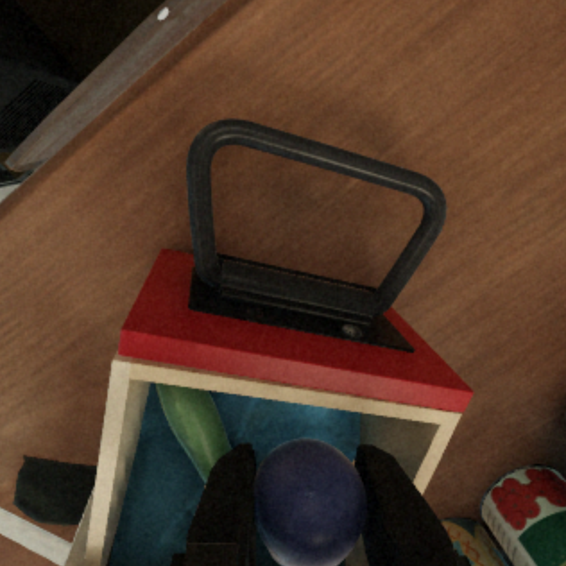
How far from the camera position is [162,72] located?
15.8 centimetres

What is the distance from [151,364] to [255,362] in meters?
0.030

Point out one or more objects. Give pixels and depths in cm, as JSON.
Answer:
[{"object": "drawer", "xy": [323, 353], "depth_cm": 12.6}, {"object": "purple toy eggplant", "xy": [294, 480], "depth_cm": 10.9}]

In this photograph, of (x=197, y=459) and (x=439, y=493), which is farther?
(x=439, y=493)

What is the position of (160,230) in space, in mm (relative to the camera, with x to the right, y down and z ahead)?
(-59, -25, 180)

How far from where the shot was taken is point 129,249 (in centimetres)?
18.1

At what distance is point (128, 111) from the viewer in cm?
16.1

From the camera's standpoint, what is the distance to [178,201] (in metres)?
0.176

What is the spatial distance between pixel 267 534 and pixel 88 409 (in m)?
0.144

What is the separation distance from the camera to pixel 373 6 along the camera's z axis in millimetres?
159

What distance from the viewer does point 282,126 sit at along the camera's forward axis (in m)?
0.171

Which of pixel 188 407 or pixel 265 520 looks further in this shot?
pixel 188 407

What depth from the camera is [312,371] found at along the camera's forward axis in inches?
4.68

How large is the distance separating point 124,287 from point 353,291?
0.366 feet

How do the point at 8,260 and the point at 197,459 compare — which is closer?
the point at 197,459

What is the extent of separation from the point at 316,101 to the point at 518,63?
0.305 ft

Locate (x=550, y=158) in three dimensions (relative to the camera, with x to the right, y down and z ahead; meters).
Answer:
(0.131, -0.061, 0.193)

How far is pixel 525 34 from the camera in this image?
0.171 m
